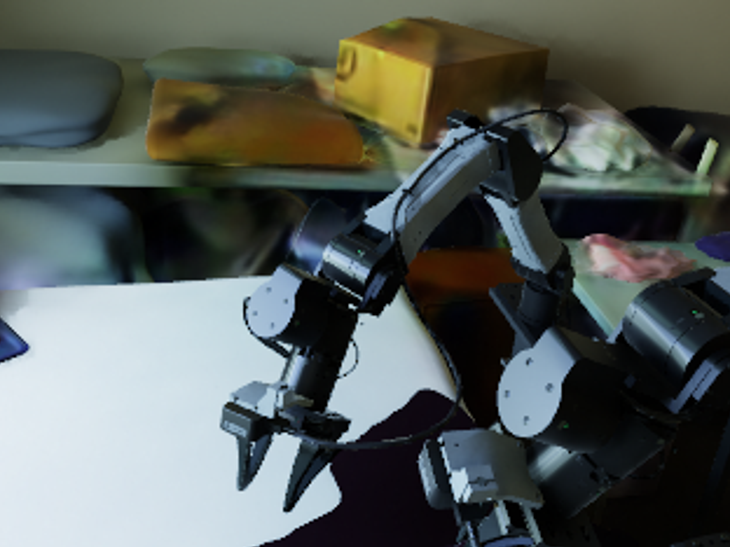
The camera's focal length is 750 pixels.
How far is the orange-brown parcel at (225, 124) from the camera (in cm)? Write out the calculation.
Real size ~ 48.1 cm
Edges: (150, 118), (360, 135)
Size in pixels = sqrt((360 - 150)**2 + (135 - 118)**2) = 211 px
Depth = focal length * real size / size in pixels = 750 * 48.1 / 211 = 171.0 cm
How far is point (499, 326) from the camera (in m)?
1.706
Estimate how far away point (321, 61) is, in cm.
247.4
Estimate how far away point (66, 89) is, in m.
1.690
